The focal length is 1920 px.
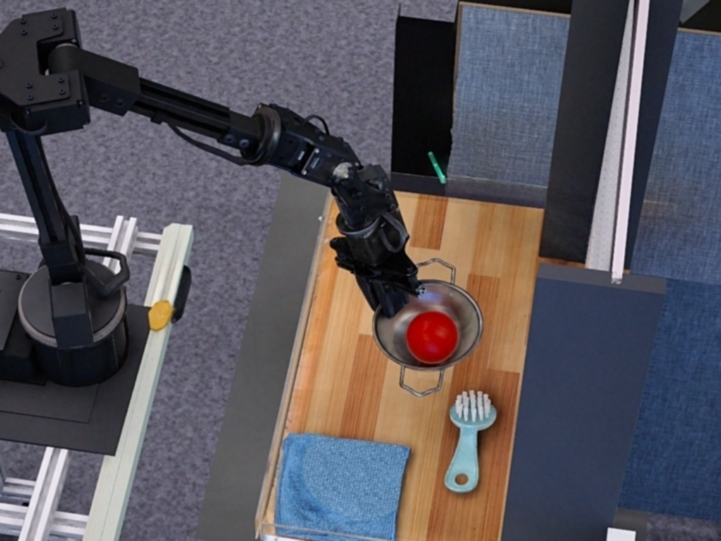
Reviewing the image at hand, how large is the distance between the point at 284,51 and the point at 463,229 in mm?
1027

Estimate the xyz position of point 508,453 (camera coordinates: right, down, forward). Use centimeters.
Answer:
(13.1, 16.2, 170.3)

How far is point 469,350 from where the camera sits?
5.431 ft

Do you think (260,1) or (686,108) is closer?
(686,108)

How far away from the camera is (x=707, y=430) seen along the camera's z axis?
7.108ft

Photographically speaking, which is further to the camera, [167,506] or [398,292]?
[167,506]

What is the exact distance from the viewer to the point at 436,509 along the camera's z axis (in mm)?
1668

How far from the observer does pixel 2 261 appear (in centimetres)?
258.2

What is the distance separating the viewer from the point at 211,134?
1531 millimetres

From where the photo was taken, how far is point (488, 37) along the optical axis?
1729 millimetres

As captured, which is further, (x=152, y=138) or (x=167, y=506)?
(x=152, y=138)

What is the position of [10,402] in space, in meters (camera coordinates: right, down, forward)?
(-0.312, 0.118, 1.714)

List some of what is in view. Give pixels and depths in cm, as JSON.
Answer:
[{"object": "light blue brush", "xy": [468, 417], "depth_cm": 170.5}]

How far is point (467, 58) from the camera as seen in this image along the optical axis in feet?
5.76

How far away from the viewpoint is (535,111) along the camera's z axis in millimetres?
1797

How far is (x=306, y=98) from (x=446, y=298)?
110.4cm

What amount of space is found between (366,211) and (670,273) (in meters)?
0.47

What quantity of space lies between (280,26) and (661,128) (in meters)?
1.16
